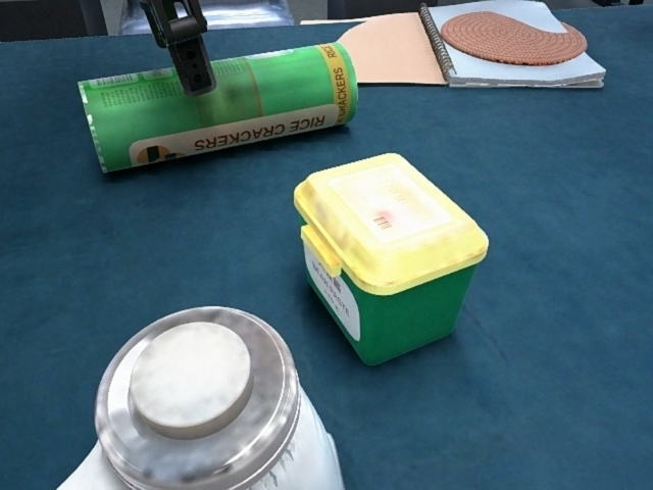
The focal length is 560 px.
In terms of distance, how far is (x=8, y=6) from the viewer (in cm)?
72.5

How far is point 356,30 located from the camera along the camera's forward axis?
0.648 m

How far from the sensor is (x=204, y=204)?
0.387 meters

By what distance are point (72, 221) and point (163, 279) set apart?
9.1cm

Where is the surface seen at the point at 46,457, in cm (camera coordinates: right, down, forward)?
(-12.3, 9.3, 24.4)

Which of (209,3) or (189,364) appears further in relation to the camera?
(209,3)

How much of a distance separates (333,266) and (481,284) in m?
0.119

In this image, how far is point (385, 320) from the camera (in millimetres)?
255

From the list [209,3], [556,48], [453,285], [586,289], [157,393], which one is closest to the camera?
[157,393]

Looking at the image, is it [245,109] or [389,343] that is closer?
[389,343]

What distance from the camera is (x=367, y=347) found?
27.1cm

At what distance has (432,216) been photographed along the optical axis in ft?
0.847

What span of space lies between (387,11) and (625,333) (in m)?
0.651

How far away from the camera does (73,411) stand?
26.2 cm

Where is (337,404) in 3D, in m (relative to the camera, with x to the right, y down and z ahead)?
(0.005, 0.076, 0.267)

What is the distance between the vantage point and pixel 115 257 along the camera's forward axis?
0.344m

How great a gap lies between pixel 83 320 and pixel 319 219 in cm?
14.6
